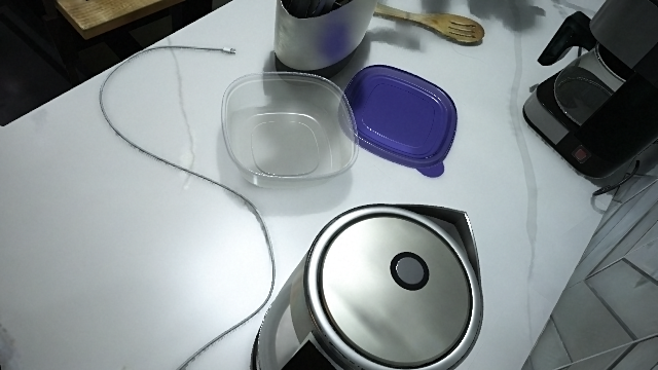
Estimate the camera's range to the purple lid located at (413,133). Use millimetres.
719
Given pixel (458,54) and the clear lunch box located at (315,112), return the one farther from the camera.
pixel (458,54)
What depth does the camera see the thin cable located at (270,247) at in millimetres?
572
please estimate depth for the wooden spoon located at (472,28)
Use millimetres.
863
